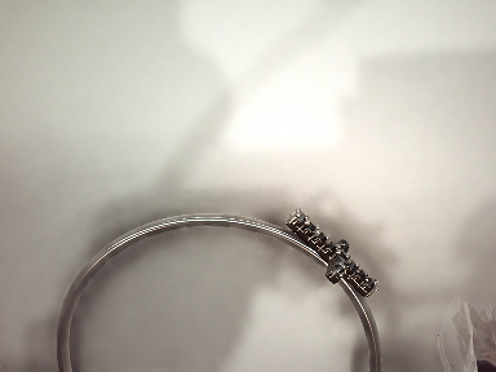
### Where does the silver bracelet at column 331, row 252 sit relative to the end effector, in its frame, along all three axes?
Right 1.7 cm, then up 2.1 cm, then forward 0.8 cm

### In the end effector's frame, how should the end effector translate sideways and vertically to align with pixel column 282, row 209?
Right 1.0 cm, then up 2.3 cm

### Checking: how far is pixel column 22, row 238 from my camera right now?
Roughly 11.2 cm

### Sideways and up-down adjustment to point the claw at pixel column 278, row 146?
Right 0.9 cm, then up 3.3 cm

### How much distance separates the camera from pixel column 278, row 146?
Roughly 10.9 cm

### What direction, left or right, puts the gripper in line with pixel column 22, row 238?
Left

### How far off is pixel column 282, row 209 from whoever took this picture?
Roughly 11.2 cm

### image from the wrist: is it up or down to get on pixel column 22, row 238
Up

